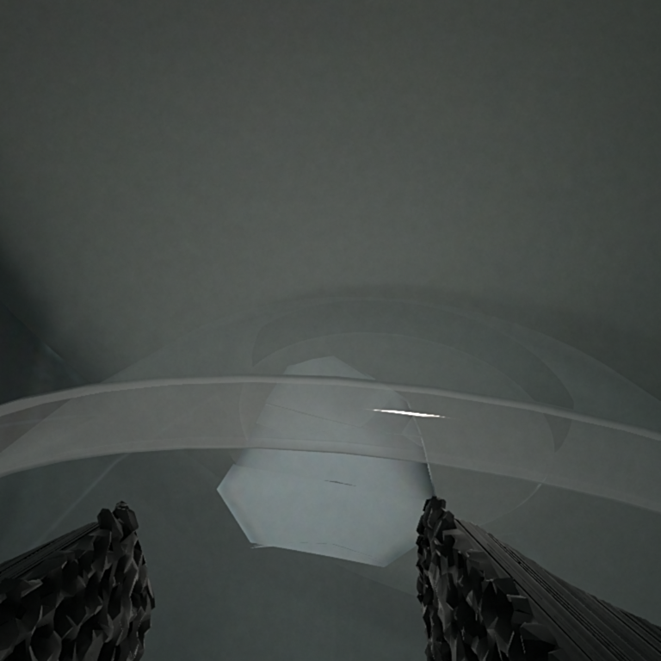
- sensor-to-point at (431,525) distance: 3.4 inches
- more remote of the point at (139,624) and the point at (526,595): the point at (139,624)
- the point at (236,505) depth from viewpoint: 4.4 inches
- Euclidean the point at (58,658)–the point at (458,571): 1.6 inches
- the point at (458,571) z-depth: 2.9 inches
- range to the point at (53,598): 2.6 inches
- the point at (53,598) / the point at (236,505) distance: 1.9 inches
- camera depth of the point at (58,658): 2.6 inches
